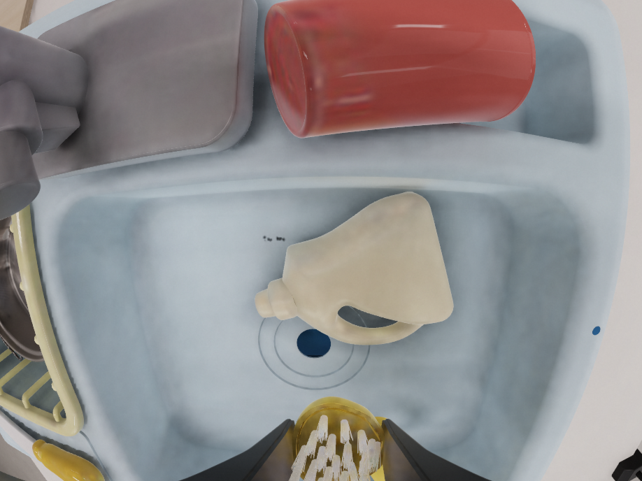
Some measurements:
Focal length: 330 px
[request] Tell me the sideways distance I'd have to cover to line up with the cream detergent bottle at [340, 266]. [inches] Number only. Use signs: + is right.
[reply] 0.1
[request] Looking at the wrist camera feed, what's the up/down separation between the cream detergent bottle at [340, 266] and the gripper's pointing line, in inches? Number only. Count up as positive.
[reply] 1.7
[request] In the approach direction, what's the distance between the fingertips and the cream detergent bottle at [340, 266], in inches? Number only.
[reply] 1.7
